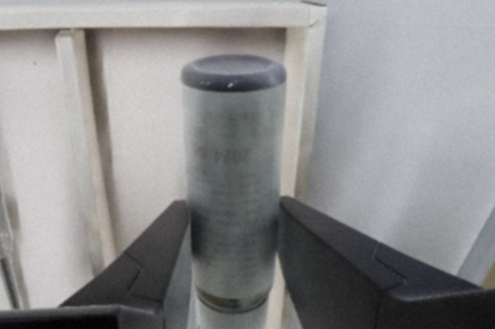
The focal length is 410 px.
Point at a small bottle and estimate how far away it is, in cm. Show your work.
Pixel: (231, 243)
Edge pixels: (233, 53), (233, 309)
Span in the image = 309 - 53 = 256 px
Actual span ≈ 6.4 cm
Distance from the camera = focal length * actual span / span in the image = 410 * 6.4 / 256 = 10.2 cm
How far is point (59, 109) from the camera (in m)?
0.170
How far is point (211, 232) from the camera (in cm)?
9.8
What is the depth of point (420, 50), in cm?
17.1
